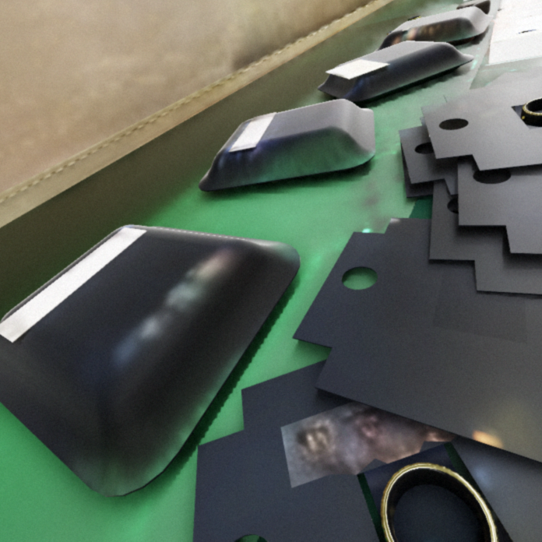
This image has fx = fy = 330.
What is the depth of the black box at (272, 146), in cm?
25.4
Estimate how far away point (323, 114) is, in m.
0.260
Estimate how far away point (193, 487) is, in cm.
10.3
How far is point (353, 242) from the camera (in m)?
0.167
